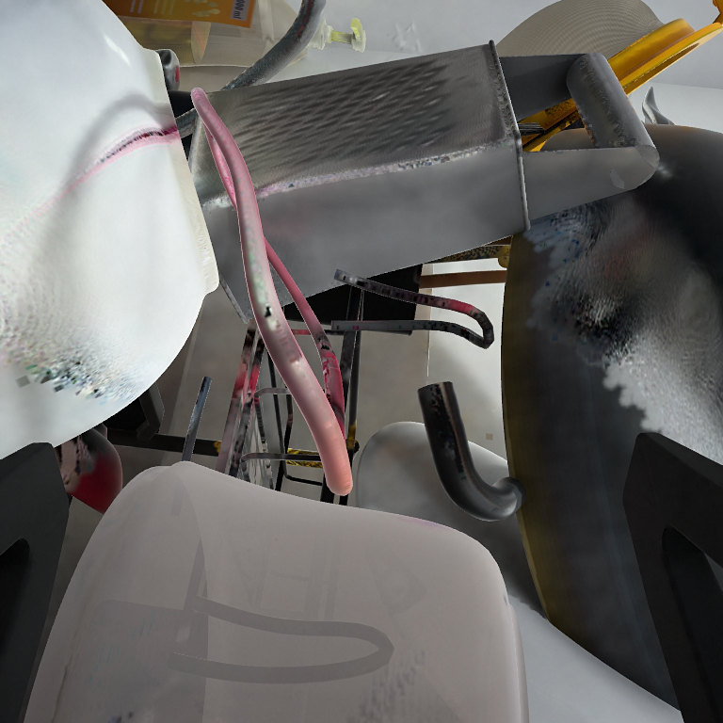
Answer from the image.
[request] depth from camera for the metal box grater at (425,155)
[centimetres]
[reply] It's 25.5cm away.
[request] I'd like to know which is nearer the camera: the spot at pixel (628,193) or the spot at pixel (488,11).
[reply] The spot at pixel (628,193) is nearer the lens.
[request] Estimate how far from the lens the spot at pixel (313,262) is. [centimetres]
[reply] Estimated at 28.3cm.
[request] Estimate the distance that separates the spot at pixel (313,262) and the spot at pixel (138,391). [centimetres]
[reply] roughly 8.4cm
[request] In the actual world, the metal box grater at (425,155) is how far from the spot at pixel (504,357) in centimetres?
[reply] About 7.5cm, straight-line.
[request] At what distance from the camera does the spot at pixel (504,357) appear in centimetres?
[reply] Approximately 26.6cm.
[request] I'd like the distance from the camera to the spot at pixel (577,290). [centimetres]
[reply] About 26.0cm from the camera.
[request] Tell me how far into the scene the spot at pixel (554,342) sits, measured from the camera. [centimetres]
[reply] It's 25.7cm away.
